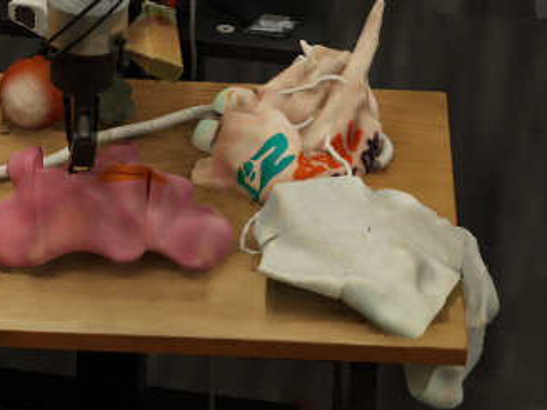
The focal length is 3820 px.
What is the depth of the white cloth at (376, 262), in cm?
420.2
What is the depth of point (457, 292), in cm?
414.8
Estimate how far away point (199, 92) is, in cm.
453.3
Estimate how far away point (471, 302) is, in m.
4.154
